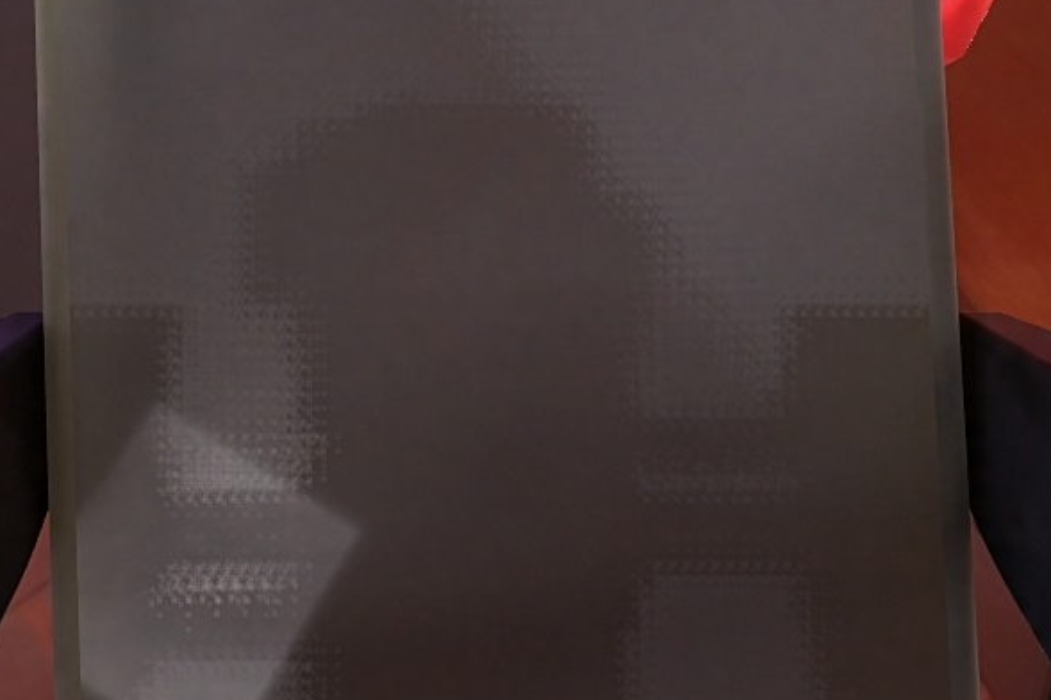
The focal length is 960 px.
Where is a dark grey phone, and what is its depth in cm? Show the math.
Position in the image: (498, 220)
Endpoints: (41, 231), (952, 205)
Size in pixels = sqrt((952 - 41)^2 + (231 - 205)^2) = 911 px
Real size ≈ 7.3 cm
Depth = focal length * real size / size in pixels = 960 * 7.3 / 911 = 7.7 cm
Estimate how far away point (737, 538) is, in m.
0.077
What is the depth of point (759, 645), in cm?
7.6
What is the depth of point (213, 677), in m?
0.076
